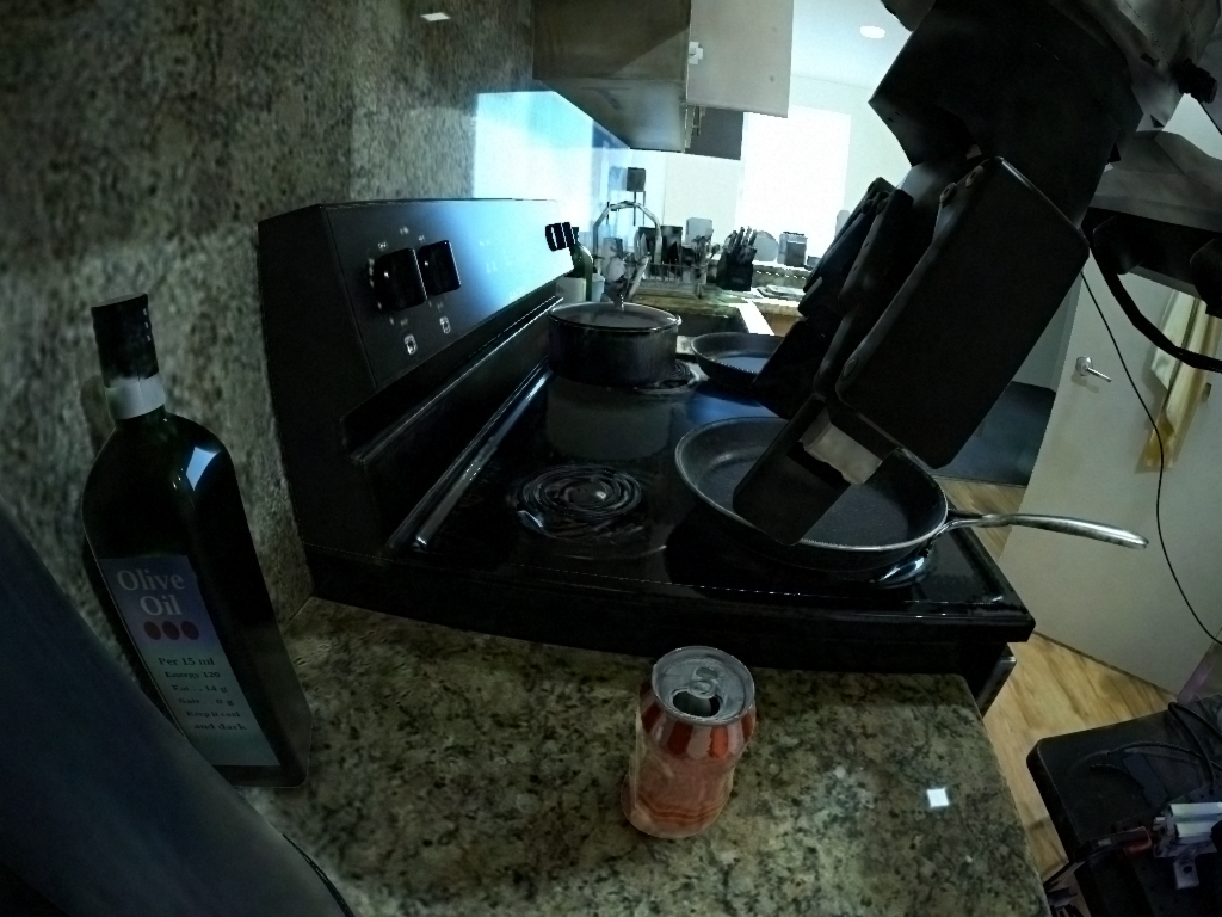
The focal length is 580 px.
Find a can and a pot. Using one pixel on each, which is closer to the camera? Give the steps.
Can: at (686, 756), depth ≈ 24.7 cm
Pot: at (567, 357), depth ≈ 85.7 cm
Depths: 24.7 < 85.7
Closer: can
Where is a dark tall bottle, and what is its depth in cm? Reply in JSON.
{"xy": [223, 670], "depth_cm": 24.3}
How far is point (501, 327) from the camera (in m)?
0.780
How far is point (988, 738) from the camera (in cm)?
35.4
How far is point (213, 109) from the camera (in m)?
0.267
